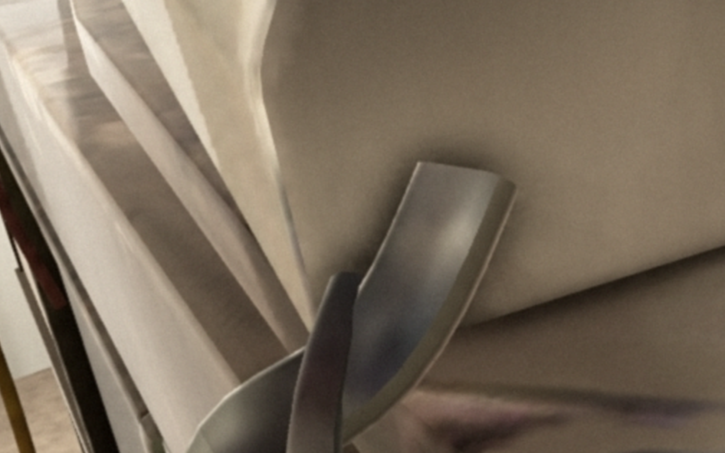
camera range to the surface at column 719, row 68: 150 mm
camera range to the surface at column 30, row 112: 423 mm
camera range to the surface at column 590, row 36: 145 mm
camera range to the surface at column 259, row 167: 154 mm
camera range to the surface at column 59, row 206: 441 mm
